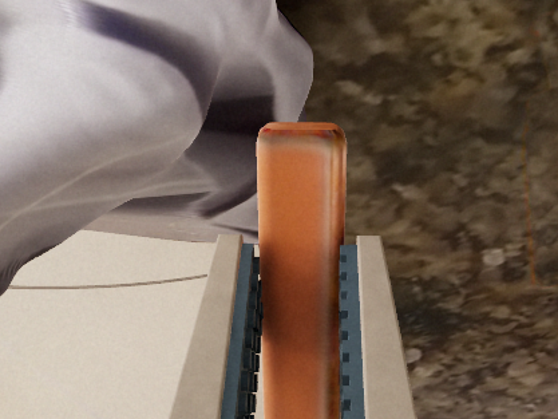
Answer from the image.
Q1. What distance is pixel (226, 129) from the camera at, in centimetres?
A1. 21.6 centimetres

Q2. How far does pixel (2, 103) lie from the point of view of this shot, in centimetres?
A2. 17.4 centimetres

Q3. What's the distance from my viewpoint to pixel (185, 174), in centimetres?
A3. 22.7 centimetres

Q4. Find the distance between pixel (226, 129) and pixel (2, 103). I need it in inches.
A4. 2.5 inches

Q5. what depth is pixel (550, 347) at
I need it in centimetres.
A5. 35.2 centimetres

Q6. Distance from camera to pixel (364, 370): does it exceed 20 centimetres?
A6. No

